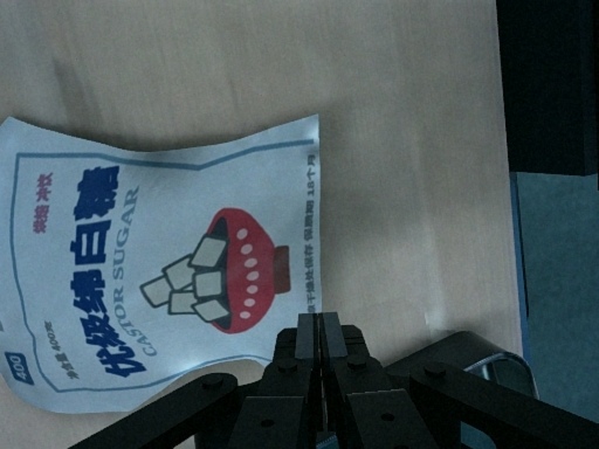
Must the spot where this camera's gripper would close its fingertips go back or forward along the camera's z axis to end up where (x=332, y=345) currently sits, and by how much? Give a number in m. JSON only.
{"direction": "back", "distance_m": 0.025}

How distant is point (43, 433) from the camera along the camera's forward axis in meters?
0.225

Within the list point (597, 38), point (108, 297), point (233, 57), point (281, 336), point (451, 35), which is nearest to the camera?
point (281, 336)

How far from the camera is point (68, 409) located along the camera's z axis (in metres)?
0.218

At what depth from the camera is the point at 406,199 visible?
25.0 centimetres

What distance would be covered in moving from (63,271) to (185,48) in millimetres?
116

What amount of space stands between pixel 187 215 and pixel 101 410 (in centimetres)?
11.4

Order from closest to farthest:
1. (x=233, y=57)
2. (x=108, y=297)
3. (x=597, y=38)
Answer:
(x=108, y=297) → (x=233, y=57) → (x=597, y=38)

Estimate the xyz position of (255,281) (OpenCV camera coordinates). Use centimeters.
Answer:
(-1.9, 2.4, 19.0)

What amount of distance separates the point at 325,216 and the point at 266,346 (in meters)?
0.077

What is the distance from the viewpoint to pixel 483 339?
0.259m

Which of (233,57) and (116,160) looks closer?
(116,160)

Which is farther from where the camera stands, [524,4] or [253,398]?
[524,4]

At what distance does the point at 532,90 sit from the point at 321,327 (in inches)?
10.22

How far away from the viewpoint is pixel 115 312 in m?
0.184

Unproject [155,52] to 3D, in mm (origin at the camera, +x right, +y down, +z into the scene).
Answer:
(-68, -81, 208)

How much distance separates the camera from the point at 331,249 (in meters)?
0.245

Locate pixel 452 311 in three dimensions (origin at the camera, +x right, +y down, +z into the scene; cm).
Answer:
(9.3, 5.3, 27.0)

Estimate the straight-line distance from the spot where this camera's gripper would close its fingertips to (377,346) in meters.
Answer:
0.122

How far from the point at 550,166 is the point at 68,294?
30.3 cm

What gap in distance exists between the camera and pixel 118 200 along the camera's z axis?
0.189 m

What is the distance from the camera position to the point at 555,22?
27.6cm

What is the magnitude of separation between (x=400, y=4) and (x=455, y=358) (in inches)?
7.65

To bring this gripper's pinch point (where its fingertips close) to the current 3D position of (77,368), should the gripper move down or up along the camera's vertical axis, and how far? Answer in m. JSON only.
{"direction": "down", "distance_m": 0.025}

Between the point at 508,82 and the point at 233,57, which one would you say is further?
the point at 508,82

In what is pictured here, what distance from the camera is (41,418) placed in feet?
0.732

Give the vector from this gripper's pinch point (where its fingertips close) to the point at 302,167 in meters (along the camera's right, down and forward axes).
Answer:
(-0.006, -0.066, 0.040)
